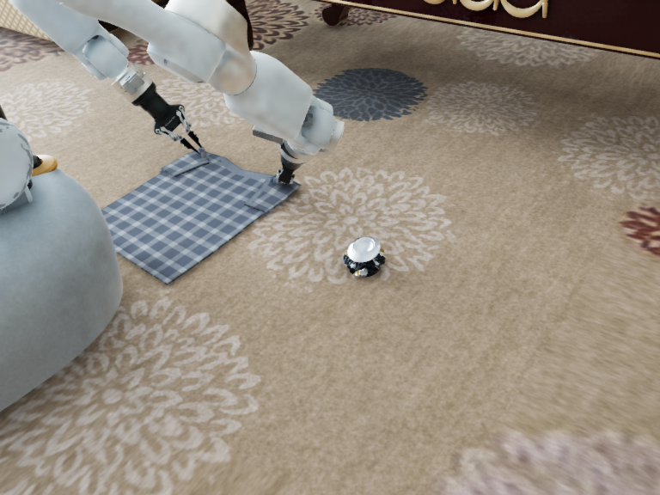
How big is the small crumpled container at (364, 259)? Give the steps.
Actual size ≈ 8.0 cm
Edge pixels: (349, 271), (379, 242)
Size in pixels = √((379 − 349)² + (271 − 242)²) = 42 px
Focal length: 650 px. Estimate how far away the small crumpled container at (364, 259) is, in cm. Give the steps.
Depth = focal length × actual size / size in pixels = 650 × 8.0 / 42 = 123.8 cm
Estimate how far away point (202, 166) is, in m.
1.56
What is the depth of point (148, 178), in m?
1.54
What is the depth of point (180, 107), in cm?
152.8
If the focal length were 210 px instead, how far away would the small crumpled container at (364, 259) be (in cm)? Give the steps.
Depth = focal length × actual size / size in pixels = 210 × 8.0 / 42 = 40.0 cm
